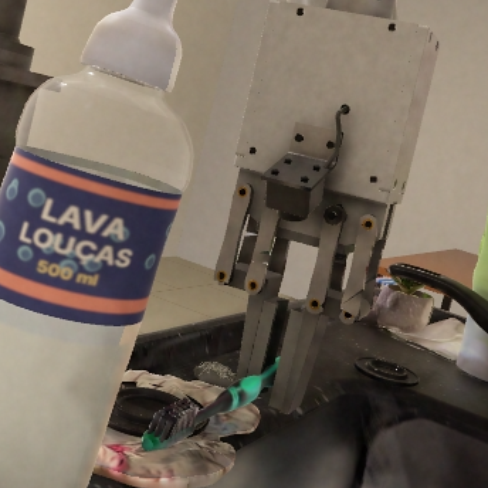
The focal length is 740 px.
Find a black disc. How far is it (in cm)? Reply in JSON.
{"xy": [399, 372], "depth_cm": 73.6}
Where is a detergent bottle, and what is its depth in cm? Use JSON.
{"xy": [64, 270], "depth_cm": 23.7}
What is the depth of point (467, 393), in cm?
73.6
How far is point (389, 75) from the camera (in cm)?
38.2
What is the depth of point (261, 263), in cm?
40.7
